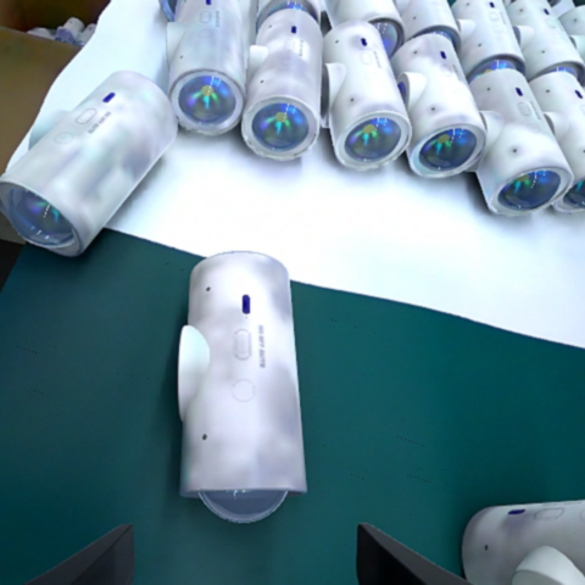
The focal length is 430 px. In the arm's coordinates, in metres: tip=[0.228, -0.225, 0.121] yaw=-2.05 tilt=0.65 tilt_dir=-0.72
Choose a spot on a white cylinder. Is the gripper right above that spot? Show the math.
White cylinder: pixel (243, 355)
Where the gripper would land: (211, 540)
Error right in the image ≈ 0.003 m
Error up in the image ≈ 0.063 m
Image right, in the arm's axes = (cos(yaw), sin(yaw)) = (cos(-2.05), sin(-2.05)) = (-0.461, -0.887)
Image up, in the arm's axes = (-sin(yaw), cos(yaw)) = (0.887, -0.461)
Move = error right × image right + error up × image up = 0.003 × (-0.461, -0.887) + 0.063 × (0.887, -0.461) = (0.054, -0.032) m
Goal = tip + move = (0.228, -0.225) + (0.054, -0.032) = (0.282, -0.257) m
Distance to move = √(0.054² + (-0.032)²) = 0.063 m
Lined up (within 0.02 m)? 0.063 ≥ 0.02, so no
